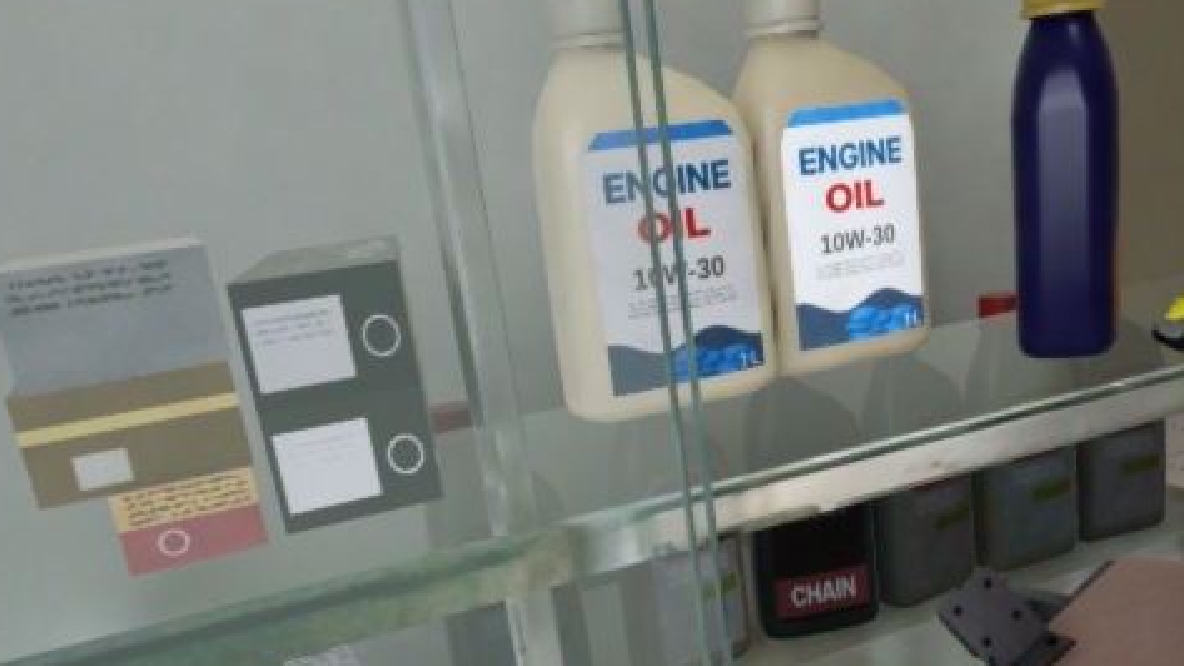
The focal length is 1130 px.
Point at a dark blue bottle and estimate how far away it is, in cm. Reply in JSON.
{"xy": [1050, 259], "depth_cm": 64.2}
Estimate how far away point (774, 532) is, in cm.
98.8
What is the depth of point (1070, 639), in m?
0.42
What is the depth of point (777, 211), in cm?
66.9
